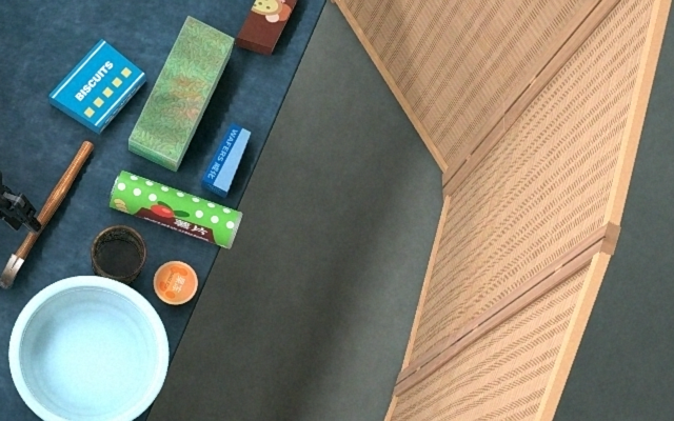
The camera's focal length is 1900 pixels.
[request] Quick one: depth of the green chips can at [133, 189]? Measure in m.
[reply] 3.31
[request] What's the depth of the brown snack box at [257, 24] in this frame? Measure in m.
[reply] 3.42
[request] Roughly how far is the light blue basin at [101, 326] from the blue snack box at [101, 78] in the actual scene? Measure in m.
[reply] 0.44
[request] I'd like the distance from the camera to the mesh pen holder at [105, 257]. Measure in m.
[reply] 3.35
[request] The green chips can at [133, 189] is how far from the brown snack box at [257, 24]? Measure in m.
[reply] 0.38
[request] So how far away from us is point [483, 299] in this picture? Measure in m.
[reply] 3.29
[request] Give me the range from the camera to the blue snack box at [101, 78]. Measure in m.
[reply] 3.36
